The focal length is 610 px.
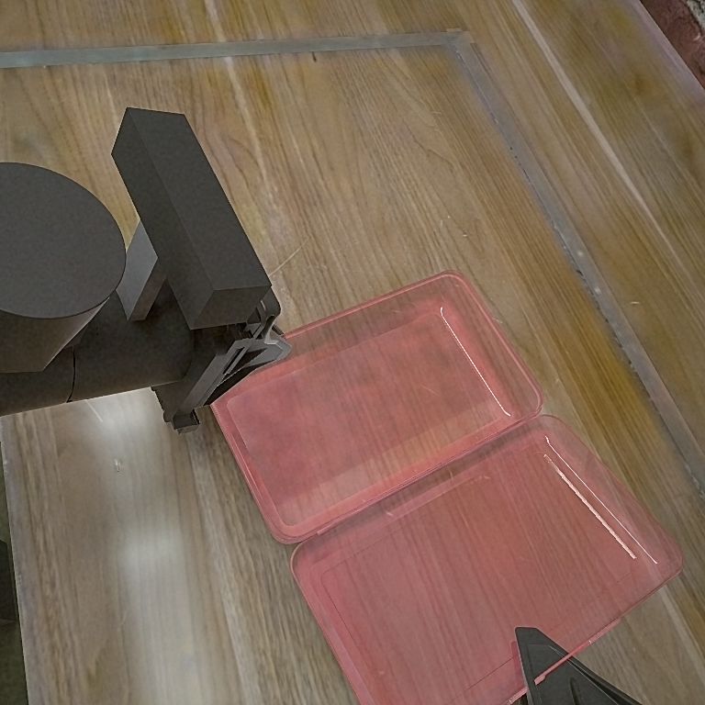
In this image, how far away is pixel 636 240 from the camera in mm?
557

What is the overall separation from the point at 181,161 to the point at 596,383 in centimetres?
36.9

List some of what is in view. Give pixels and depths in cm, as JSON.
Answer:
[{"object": "pink pencil case", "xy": [467, 486], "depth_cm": 40.1}]

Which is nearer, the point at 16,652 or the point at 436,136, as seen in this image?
the point at 436,136

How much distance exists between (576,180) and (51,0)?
1.671ft

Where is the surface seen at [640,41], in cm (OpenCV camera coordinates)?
(33.0, -35.6, 69.5)

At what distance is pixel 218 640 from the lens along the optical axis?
353 mm

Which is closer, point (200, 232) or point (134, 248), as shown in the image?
point (200, 232)

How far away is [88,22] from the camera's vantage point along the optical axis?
545mm

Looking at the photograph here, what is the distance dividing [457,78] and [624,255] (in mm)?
242

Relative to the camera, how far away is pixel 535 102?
614 mm

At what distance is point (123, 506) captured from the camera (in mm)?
375

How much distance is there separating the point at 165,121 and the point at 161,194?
0.039 metres

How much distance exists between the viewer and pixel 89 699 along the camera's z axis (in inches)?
12.96

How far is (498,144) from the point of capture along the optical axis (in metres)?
0.578

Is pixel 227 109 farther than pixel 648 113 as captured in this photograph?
No

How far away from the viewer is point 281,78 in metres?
0.561

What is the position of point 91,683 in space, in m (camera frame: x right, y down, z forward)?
(-0.143, 0.181, 0.332)
